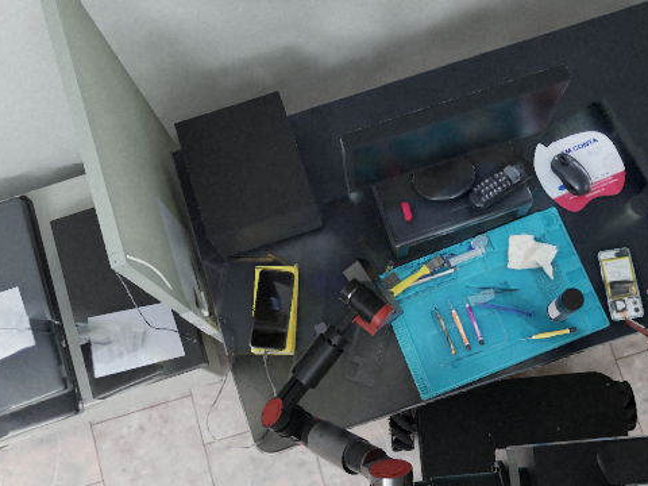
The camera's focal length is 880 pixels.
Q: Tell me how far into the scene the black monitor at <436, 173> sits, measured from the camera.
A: 6.5 ft
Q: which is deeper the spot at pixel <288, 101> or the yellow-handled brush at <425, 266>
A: the spot at pixel <288, 101>
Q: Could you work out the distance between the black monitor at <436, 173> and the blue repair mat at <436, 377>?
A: 1.5 ft
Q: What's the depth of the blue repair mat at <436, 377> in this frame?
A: 6.5 ft
